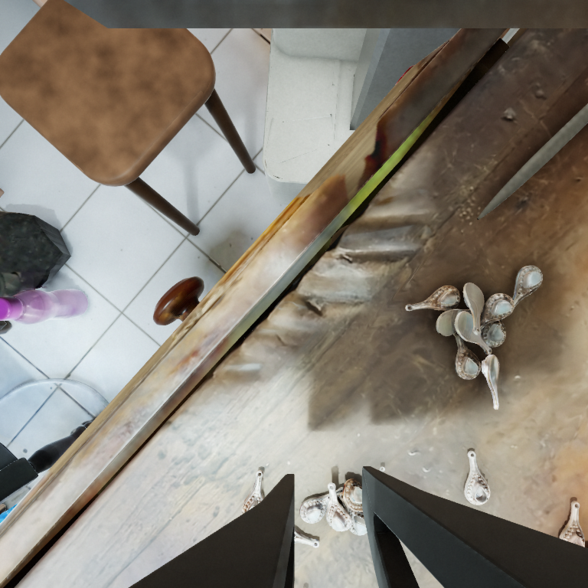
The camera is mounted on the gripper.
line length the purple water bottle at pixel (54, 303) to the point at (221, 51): 863 mm.
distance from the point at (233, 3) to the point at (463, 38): 224 mm.
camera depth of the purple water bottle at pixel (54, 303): 808 mm.
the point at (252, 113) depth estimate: 927 mm.
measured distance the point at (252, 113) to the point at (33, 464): 1065 mm.
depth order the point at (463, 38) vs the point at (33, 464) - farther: The point at (33, 464).
